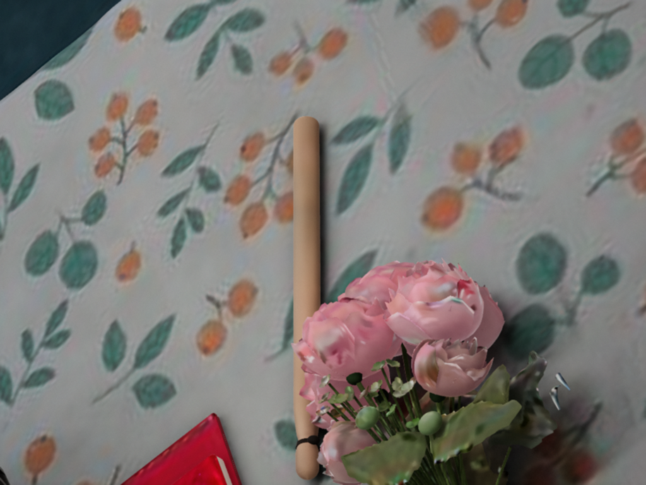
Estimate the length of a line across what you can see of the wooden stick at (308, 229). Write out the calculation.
Physical size ≈ 1.5 cm
Endpoints: (293, 229), (319, 229)
Size in the image = 319 − 293 = 26 px
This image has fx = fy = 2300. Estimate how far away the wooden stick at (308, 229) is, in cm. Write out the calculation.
Distance from the camera = focal length × physical size / size in the image = 2300 × 1.5 / 26 = 132.7 cm
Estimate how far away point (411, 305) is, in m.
1.160
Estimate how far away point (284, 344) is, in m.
1.313
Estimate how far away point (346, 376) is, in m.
1.189
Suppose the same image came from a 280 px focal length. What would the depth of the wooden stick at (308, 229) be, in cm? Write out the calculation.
Distance from the camera = focal length × physical size / size in the image = 280 × 1.5 / 26 = 16.2 cm
